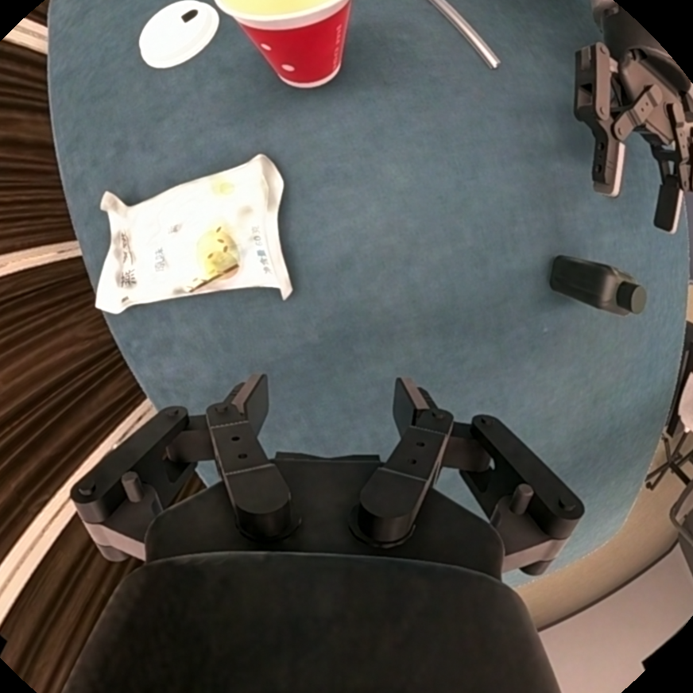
real distance the white snack bag at pixel (213, 217) to the clear plastic strip at pixel (461, 27) = 0.27 m
viewer distance to the black bottle at pixel (617, 285) = 0.16 m
viewer distance to the clear plastic strip at pixel (461, 27) = 0.15 m
distance between point (284, 49) and the black bottle at pixel (617, 285) = 0.27 m
distance between point (270, 282) and point (9, 442) = 0.64 m
the white snack bag at pixel (213, 217) or point (401, 470) in front = Point (401, 470)
